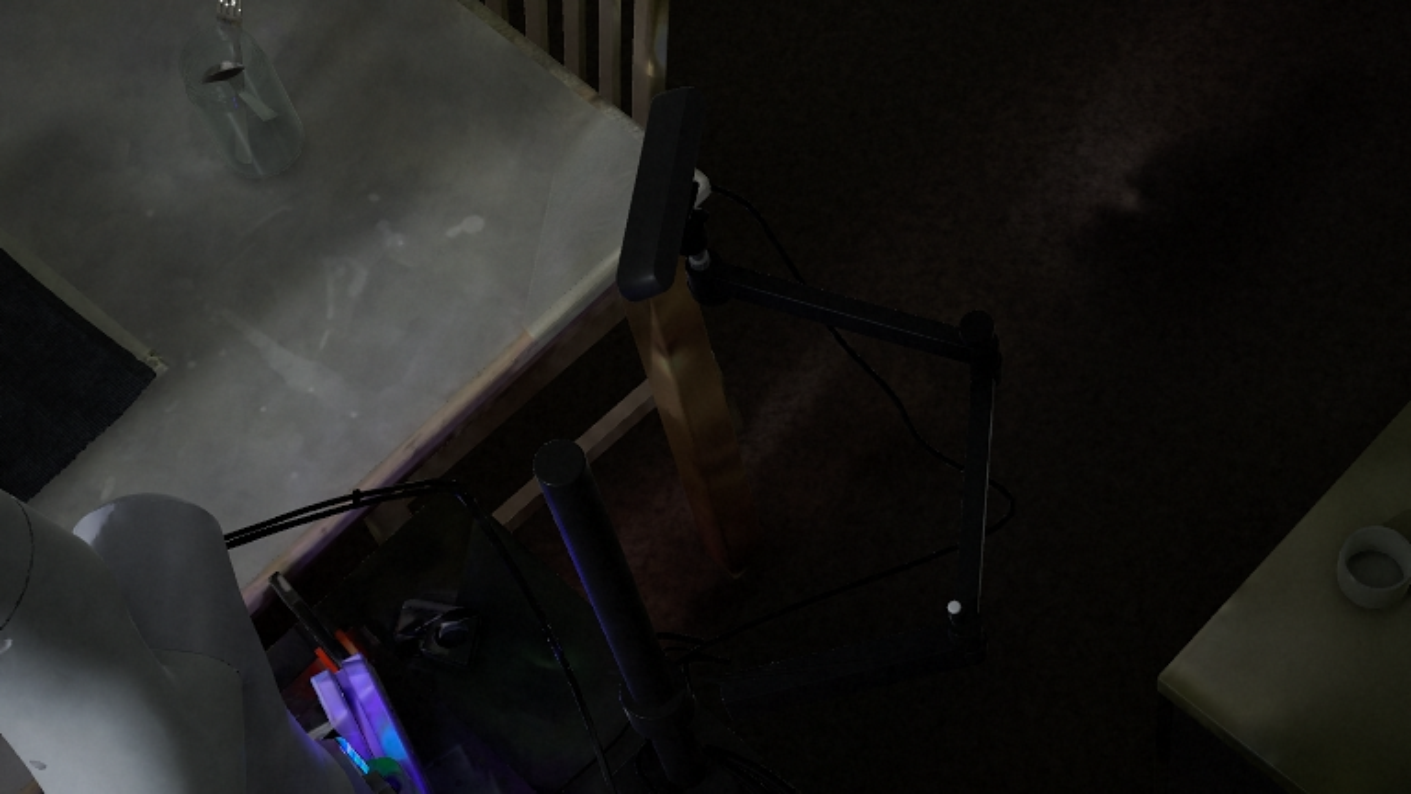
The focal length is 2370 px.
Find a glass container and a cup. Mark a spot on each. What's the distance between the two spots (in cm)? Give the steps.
Glass container: at (241, 113), depth ≈ 201.4 cm
Cup: at (1362, 568), depth ≈ 209.7 cm
Difference across the image ≈ 105.0 cm
Depth difference = 209.7 - 201.4 = 8.3 cm
Total distance = √(difference across the image² + depth difference²) = √(105.0² + 8.3²) = 105.3 cm
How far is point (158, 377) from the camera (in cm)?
201.7
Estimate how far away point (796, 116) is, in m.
2.973
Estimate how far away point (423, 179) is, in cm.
207.7
